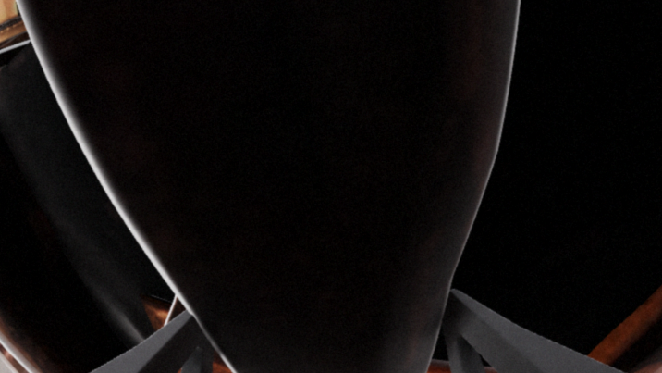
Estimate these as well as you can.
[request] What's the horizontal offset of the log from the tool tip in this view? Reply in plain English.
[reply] For the log: 9.8 inches to the left.
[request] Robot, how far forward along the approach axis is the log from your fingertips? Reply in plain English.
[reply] 4.5 inches ahead.
